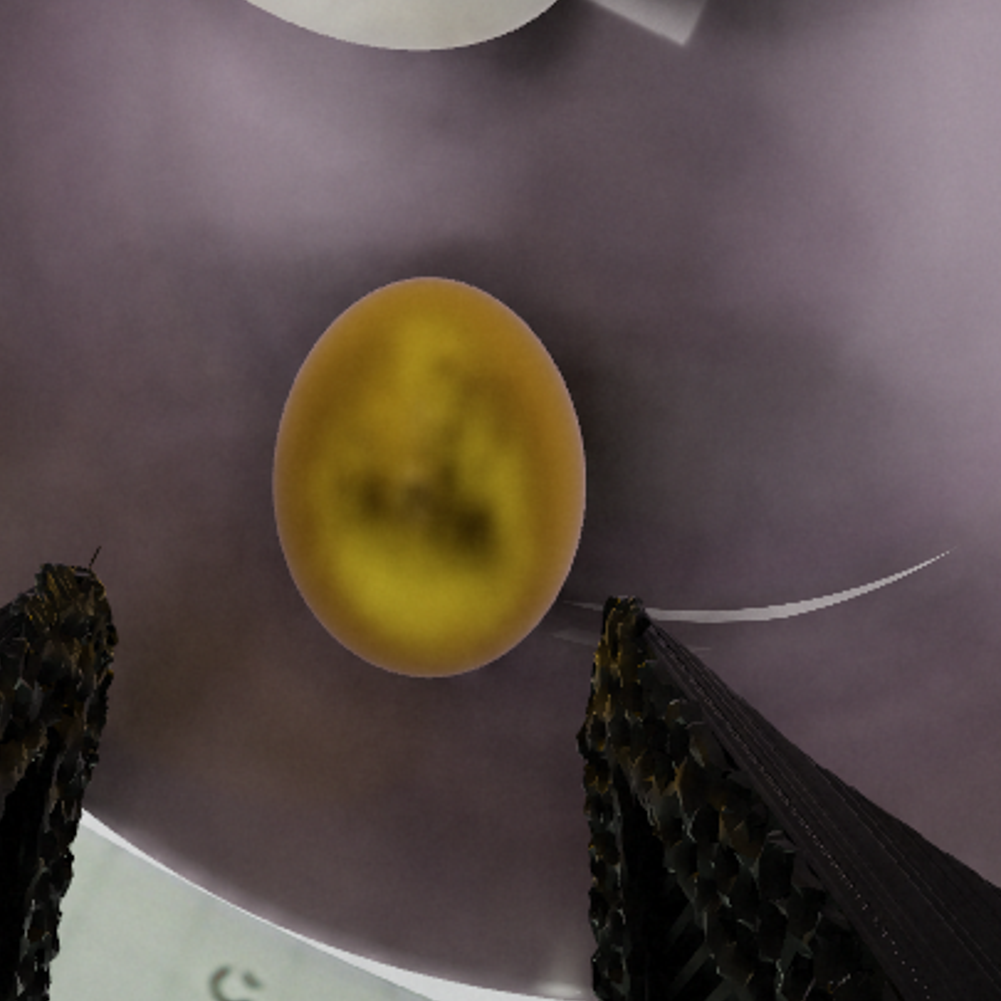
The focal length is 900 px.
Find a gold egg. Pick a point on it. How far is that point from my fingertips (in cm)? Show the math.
Where the fingertips would meet: pixel (348, 631), depth: about 10.0 cm
Gold egg: pixel (463, 535), depth: about 10.5 cm
Ahead = object depth - fingertip depth = 10.5 - 10.0 = 0.5 cm
Right of the fingertips: about 1.3 cm
Down from the fingertips: about -1.0 cm
Straight-line distance = sqrt(ahead^2 + right^2 + down^2) = sqrt(0.5^2 + 1.3^2 + (-1.0)^2) = 1.7 cm
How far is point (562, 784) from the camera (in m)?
0.145
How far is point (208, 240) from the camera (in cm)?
13.7
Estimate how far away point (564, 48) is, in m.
0.109
